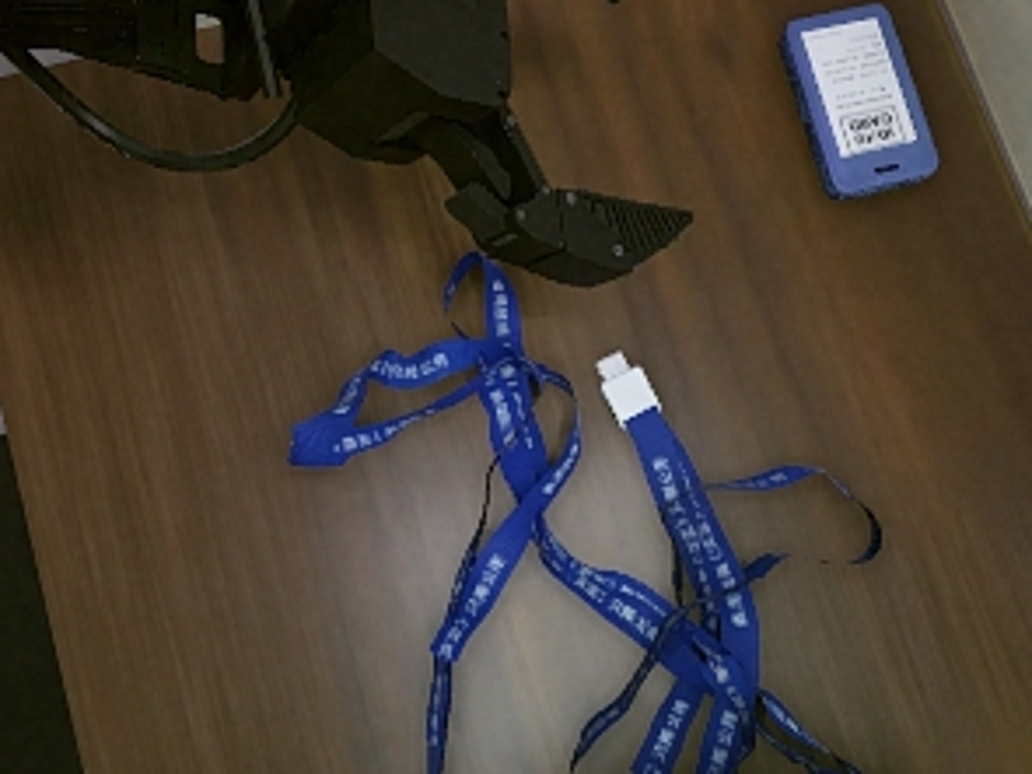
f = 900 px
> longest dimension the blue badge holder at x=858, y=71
108 mm.
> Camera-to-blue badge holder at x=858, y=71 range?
541 mm.
